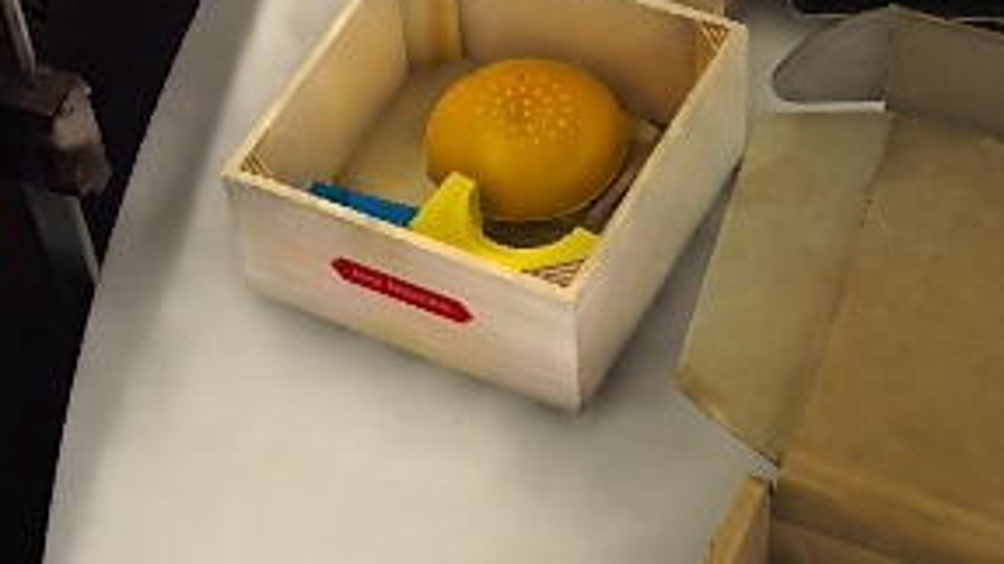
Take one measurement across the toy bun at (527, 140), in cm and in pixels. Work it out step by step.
Physical size ≈ 7.0 cm
Edges: (426, 140), (626, 140)
Size in pixels = 626 - 426 = 200 px
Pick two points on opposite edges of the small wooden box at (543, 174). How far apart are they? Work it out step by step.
Physical size ≈ 14.8 cm
Edges: (291, 77), (692, 232)
Size in pixels = sqrt((692 - 291)^2 + (232 - 77)^2) = 430 px
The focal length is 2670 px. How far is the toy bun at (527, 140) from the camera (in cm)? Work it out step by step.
Depth = focal length * physical size / size in pixels = 2670 * 7.0 / 200 = 93.5 cm
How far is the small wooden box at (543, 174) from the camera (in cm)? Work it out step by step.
Depth = focal length * physical size / size in pixels = 2670 * 14.8 / 430 = 91.9 cm
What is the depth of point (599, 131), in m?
0.930
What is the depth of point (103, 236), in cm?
196.7
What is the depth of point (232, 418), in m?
0.909
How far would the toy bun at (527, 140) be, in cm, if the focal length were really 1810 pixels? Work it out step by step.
Depth = focal length * physical size / size in pixels = 1810 * 7.0 / 200 = 63.4 cm
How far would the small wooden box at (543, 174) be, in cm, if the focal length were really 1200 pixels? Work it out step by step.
Depth = focal length * physical size / size in pixels = 1200 * 14.8 / 430 = 41.3 cm
